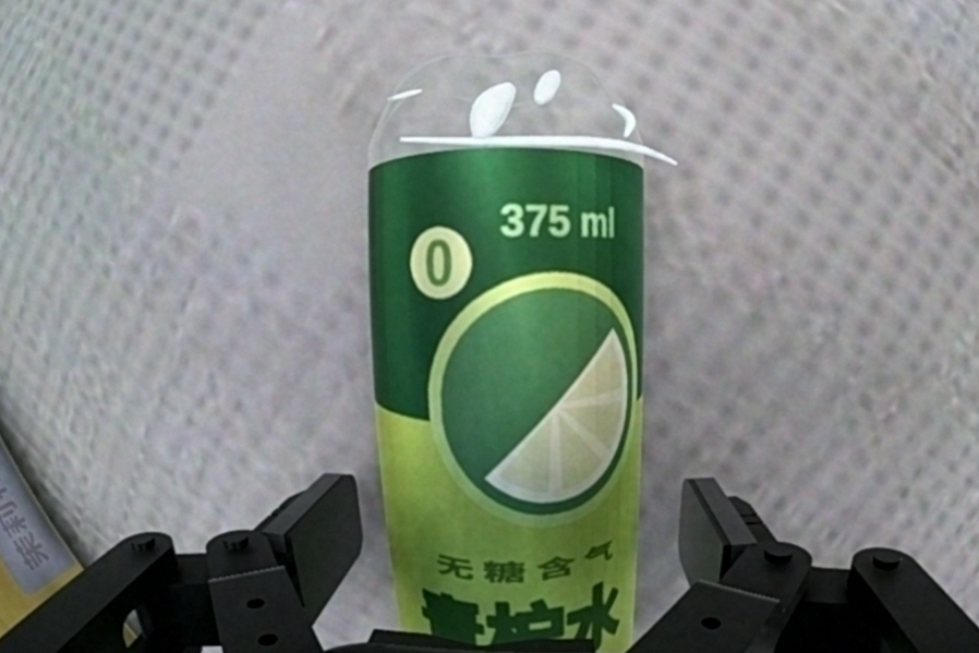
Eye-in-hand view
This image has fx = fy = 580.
How much does the wrist need to advance for the fingertips to be even with the surface at column 45, row 522 (cm)? Answer in JSON.
=> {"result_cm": 1.4}
what in-plane offset gets the end effector aligned with the surface at column 45, row 522 in the wrist cam view
In cm, please. Answer in JSON. Positive means right and down.
=> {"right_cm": -19.2, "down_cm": 3.2}
